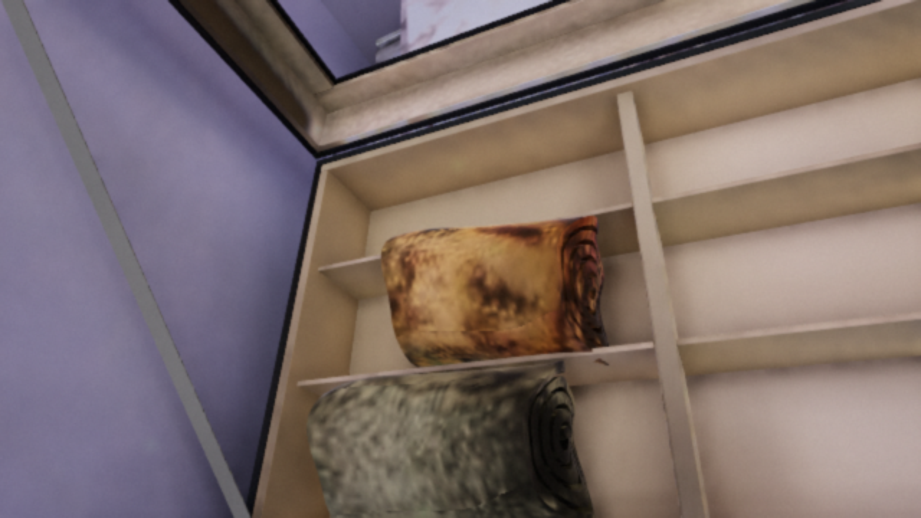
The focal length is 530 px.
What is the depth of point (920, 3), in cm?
19.6
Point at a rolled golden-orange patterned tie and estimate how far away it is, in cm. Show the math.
Location: (487, 266)
Edges: (388, 301), (602, 282)
Span in the image = √((602 - 388)² + (301 - 282)²) = 215 px
Real span ≈ 8.4 cm
Distance from the camera = focal length × real span / span in the image = 530 × 8.4 / 215 = 20.7 cm
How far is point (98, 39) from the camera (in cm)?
23.6
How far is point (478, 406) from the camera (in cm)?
17.1
